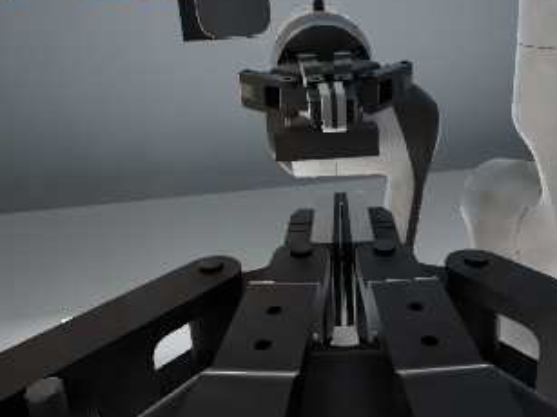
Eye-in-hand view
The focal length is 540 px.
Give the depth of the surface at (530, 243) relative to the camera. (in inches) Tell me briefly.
Somewhere near 20.6 inches.
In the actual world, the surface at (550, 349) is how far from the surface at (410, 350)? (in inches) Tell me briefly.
They're about 1.3 inches apart.
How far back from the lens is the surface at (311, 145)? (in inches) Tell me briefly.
Estimated at 18.4 inches.
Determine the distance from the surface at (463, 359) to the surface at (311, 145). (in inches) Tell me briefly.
roughly 15.9 inches
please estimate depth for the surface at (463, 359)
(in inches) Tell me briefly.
The depth is 2.8 inches.
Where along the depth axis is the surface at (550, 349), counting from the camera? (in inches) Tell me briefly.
Close to 3.5 inches.
